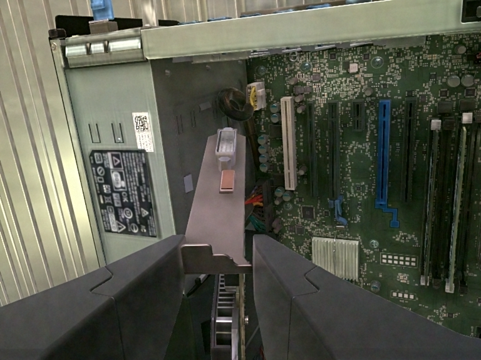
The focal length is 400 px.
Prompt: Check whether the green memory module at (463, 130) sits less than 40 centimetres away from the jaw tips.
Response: yes

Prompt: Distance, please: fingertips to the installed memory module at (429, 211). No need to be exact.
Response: 26 centimetres away.

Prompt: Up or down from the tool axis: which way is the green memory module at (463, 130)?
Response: It's down in the gripper's frame.

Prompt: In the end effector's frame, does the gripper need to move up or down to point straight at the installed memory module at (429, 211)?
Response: Move the gripper down.

